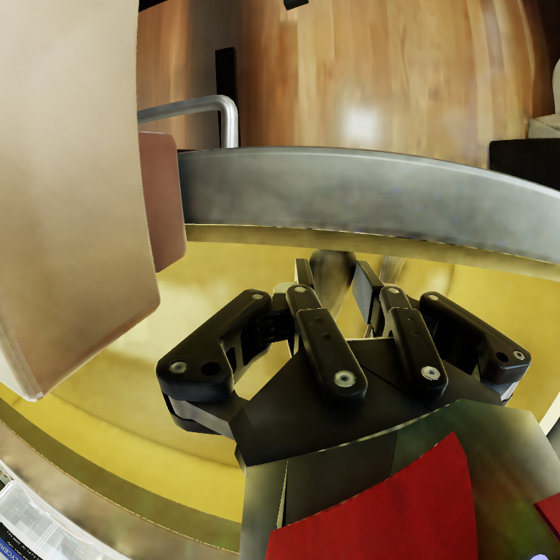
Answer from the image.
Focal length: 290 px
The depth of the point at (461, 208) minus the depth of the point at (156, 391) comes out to -30.7 centimetres.
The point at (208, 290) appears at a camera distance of 27.5 centimetres.
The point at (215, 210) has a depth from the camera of 6.3 centimetres.
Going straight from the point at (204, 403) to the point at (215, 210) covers 5.3 centimetres.
